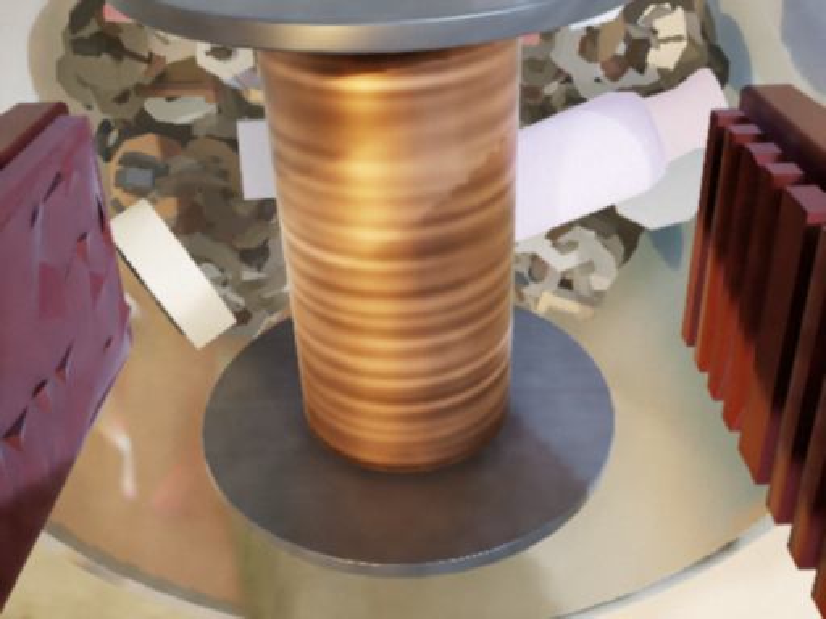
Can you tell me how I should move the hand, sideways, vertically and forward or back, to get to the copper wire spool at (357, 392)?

About 0.6 cm left, 3.0 cm down and 2.0 cm forward.

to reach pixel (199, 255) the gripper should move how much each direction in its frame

Move the gripper 3.3 cm left, 3.2 cm down and 6.2 cm forward.

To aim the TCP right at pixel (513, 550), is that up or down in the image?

Needs to go down.

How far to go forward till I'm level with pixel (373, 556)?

About 0.8 cm, forward only.

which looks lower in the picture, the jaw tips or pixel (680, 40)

The jaw tips are lower in the picture.

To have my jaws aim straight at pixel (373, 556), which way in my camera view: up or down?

Down, as the camera sees it.

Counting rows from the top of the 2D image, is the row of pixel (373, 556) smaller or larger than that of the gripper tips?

The row number is larger for pixel (373, 556).

